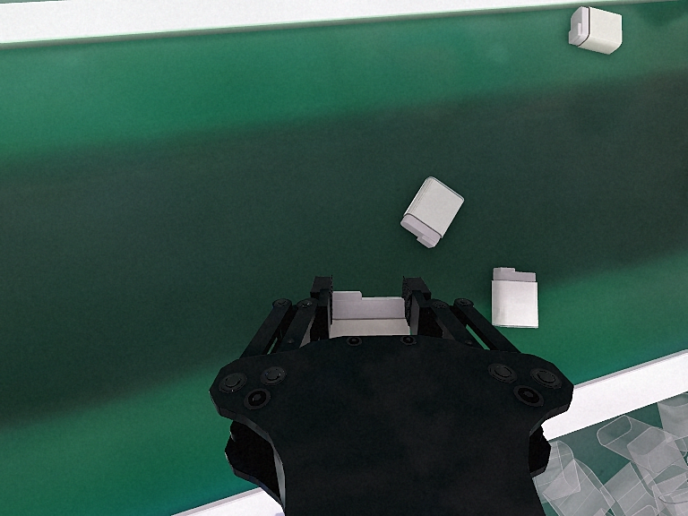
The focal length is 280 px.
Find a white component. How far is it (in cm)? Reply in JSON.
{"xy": [605, 30], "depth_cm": 31.4}
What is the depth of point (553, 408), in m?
0.06
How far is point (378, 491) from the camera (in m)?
0.05
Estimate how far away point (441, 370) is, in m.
0.07
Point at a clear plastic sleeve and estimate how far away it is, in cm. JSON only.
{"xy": [645, 448], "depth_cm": 24.6}
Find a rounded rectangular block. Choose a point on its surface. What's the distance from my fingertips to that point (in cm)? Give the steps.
Where the fingertips would meet: pixel (367, 289), depth ≈ 14.3 cm
Rounded rectangular block: pixel (437, 216), depth ≈ 26.2 cm
Ahead = object depth - fingertip depth = 26.2 - 14.3 = 11.9 cm
Right of the fingertips ≈ 7.4 cm
Down from the fingertips ≈ -5.4 cm
Distance = sqrt(ahead^2 + right^2 + down^2) = sqrt(11.9^2 + 7.4^2 + (-5.4)^2) = 15.0 cm
